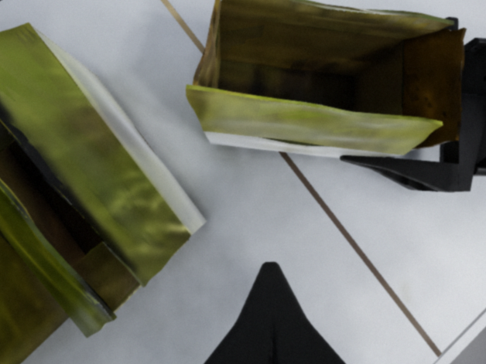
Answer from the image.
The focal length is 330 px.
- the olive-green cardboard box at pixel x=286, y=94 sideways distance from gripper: right: 1.9 centimeters
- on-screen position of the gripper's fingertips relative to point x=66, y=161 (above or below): below
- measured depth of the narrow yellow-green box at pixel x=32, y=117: 17.2 centimeters
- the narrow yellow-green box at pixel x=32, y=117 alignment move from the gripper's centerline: left: 12.3 centimeters; up: 2.6 centimeters
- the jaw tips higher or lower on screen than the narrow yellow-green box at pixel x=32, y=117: lower
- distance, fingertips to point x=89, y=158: 13.0 centimeters
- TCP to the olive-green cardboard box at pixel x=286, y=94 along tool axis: 21.6 centimeters
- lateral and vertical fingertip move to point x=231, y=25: left: 2.4 centimeters; up: 6.7 centimeters
